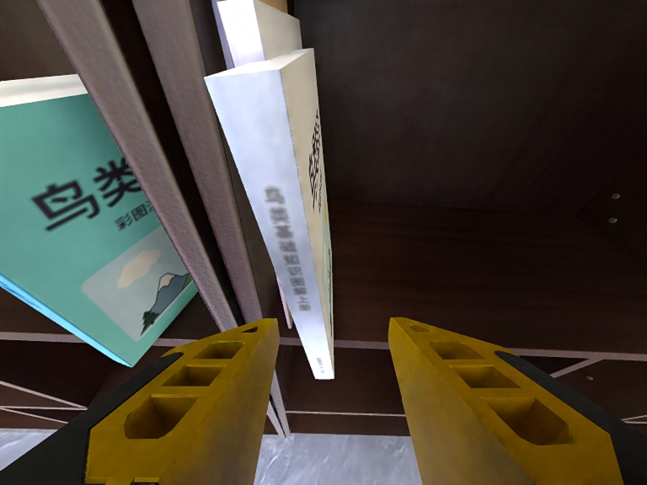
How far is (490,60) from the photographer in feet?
0.932

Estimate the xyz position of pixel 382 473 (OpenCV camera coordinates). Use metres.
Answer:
(0.204, 0.806, 0.758)

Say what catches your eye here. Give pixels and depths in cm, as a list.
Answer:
- white book (265, 132): 5.7 cm
- tall tan book (227, 55): 8.3 cm

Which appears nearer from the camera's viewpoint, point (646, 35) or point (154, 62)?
point (154, 62)

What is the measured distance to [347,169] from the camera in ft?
1.276

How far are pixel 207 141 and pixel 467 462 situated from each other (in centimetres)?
12.9

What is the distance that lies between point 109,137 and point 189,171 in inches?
1.78

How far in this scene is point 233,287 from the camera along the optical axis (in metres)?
0.167

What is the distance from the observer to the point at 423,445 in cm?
6.4

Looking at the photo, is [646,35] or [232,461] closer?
[232,461]

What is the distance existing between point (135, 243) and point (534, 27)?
0.478m

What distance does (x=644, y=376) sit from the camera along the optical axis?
467 mm

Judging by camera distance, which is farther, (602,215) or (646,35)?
(602,215)

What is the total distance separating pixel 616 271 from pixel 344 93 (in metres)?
0.495

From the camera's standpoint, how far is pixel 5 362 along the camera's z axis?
0.332m

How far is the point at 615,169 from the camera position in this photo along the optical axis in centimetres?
38.1

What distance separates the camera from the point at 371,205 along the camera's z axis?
0.427 meters

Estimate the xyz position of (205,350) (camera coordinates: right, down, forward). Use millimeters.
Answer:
(-36, 33, 66)
